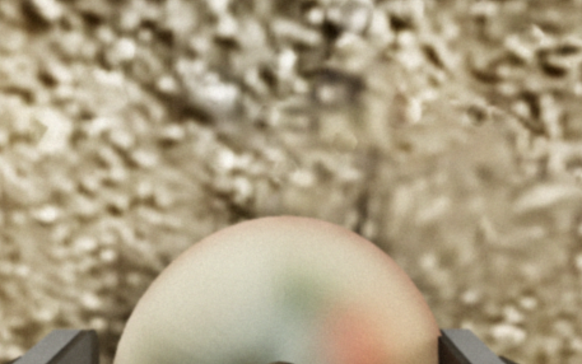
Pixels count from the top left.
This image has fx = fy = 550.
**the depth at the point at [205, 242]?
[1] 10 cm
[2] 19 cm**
1

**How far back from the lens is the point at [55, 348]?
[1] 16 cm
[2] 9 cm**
2

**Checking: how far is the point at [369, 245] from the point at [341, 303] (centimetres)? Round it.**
1 cm

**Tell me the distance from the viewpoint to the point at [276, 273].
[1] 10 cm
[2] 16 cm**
1

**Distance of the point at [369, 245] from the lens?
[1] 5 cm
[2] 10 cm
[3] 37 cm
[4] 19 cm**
2

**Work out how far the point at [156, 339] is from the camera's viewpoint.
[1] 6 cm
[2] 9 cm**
2

